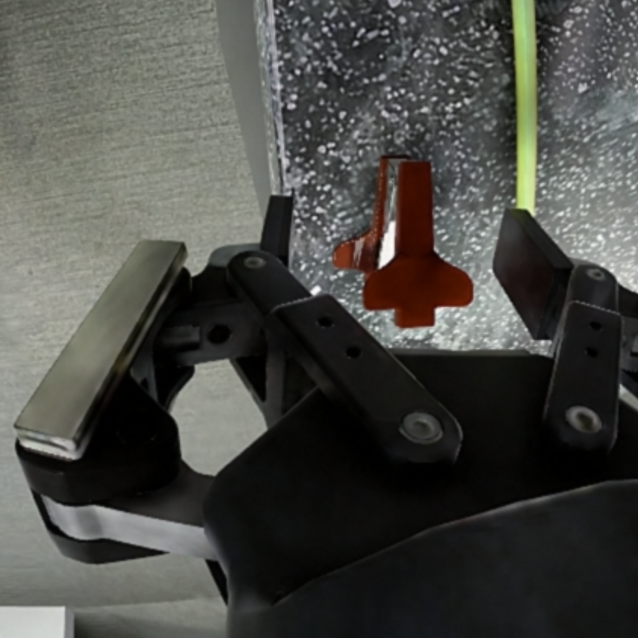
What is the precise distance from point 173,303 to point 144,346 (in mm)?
15

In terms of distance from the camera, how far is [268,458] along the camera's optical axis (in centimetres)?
8.0

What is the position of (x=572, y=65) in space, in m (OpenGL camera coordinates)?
(0.094, 0.087, -0.181)

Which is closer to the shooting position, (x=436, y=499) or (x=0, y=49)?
(x=436, y=499)

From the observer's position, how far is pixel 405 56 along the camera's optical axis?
6.59 inches

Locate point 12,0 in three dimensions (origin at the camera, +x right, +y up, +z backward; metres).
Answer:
(-0.530, 0.539, -0.790)

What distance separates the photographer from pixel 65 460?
2.84 inches

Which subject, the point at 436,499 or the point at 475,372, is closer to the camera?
the point at 436,499

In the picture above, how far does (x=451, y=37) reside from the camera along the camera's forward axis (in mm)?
166

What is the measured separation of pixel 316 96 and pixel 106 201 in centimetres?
104.8

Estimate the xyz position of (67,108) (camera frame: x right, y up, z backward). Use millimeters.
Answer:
(-471, 386, -954)

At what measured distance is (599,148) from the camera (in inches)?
8.23

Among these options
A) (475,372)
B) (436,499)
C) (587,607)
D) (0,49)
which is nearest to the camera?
(587,607)

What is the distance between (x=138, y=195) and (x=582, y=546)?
3.853 ft

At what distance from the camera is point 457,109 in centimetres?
18.4

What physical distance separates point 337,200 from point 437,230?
4.5 cm

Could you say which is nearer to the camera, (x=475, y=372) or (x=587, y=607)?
(x=587, y=607)

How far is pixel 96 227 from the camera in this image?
3.757 ft

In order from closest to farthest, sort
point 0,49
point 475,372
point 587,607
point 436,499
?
point 587,607 < point 436,499 < point 475,372 < point 0,49

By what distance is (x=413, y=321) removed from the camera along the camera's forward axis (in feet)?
0.597

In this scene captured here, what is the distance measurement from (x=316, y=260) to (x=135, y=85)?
0.907 meters

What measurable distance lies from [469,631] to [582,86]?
20.4 centimetres

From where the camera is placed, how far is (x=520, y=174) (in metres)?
0.202
